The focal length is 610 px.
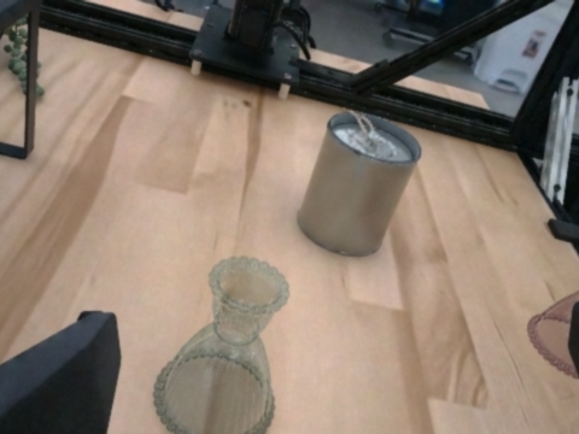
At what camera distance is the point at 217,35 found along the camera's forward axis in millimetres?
766

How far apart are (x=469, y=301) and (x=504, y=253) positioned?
0.327ft

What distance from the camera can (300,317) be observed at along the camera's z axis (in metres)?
0.423

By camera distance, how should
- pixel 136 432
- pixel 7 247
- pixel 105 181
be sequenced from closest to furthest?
pixel 136 432 < pixel 7 247 < pixel 105 181

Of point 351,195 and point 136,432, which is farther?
point 351,195

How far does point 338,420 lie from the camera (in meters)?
0.360

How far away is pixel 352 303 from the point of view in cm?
45.1

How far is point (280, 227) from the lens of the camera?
0.506 metres

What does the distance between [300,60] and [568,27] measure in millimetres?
302

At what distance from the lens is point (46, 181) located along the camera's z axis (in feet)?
1.550

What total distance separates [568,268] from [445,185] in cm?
14.6

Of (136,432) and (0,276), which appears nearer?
(136,432)

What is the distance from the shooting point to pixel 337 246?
0.492 meters

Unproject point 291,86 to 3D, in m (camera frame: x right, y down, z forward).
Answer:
(0.002, -0.158, 0.742)

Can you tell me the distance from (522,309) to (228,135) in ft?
1.036

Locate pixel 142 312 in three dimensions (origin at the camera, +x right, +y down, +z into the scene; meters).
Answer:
(-0.093, 0.061, 0.388)

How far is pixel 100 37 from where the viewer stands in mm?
710
